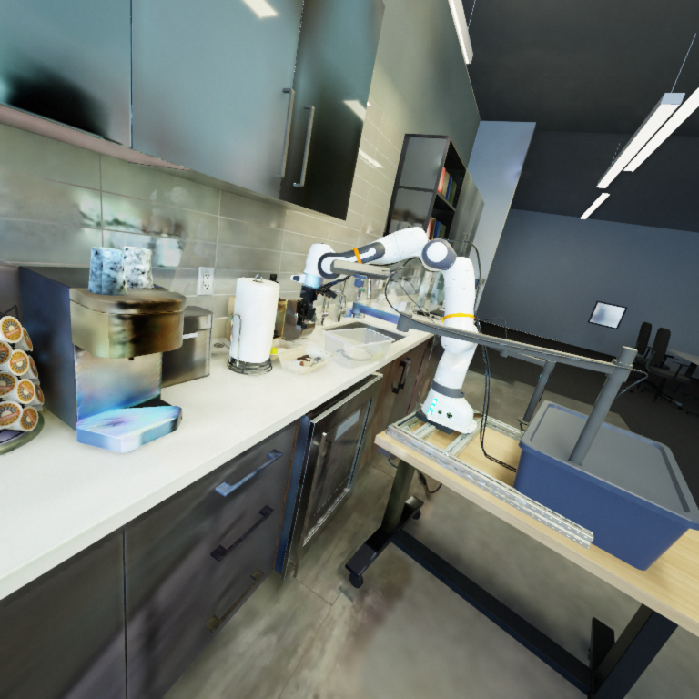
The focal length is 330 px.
How far is the white paper towel roll @ (254, 298) from the clear plastic bin @ (371, 346)? (Unit: cm) Answer: 59.3 centimetres
Which has the larger depth value, the clear plastic bin @ (371, 346) or the spot at (568, 443)? Answer: the clear plastic bin @ (371, 346)
How far from the camera would you say the white paper towel roll @ (254, 298) is? (Unit: cm) Answer: 108.7 centimetres
Depth to the cup @ (108, 261), please. (Unit: cm) Answer: 61.1 centimetres
What's the distance to the spot at (148, 459) from the camera position? (Unit: cm) Answer: 69.0 centimetres
Depth-wise, how much farther is the spot at (222, 328) than the spot at (256, 379)? (Unit: cm) Answer: 27.8 centimetres
Would you say the spot at (119, 511) or the spot at (305, 496) is farther from the camera? Answer: the spot at (305, 496)
Depth estimate for the spot at (189, 372), please. (Unit: cm) Answer: 102.9 centimetres
